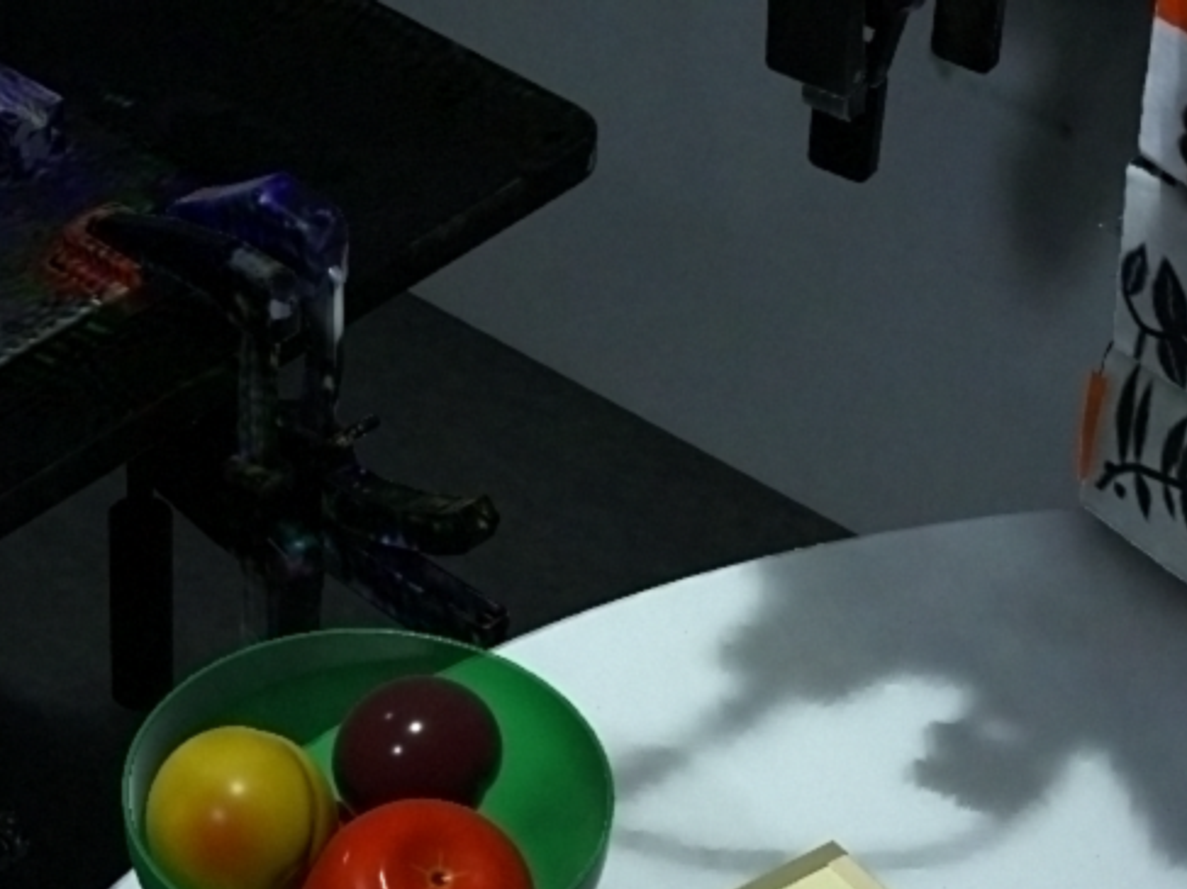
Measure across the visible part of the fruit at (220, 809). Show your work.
Real size: about 5.6 cm
Edges: (157, 774), (314, 863)
Size in the image = sqrt((314 - 157)^2 + (863 - 774)^2) = 180 px
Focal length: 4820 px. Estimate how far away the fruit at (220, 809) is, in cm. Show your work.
Distance from the camera = focal length * real size / size in the image = 4820 * 5.6 / 180 = 150.0 cm
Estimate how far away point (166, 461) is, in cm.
175.2
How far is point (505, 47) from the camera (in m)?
2.90
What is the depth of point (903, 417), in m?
2.82
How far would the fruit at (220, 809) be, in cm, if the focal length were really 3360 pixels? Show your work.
Distance from the camera = focal length * real size / size in the image = 3360 * 5.6 / 180 = 104.5 cm
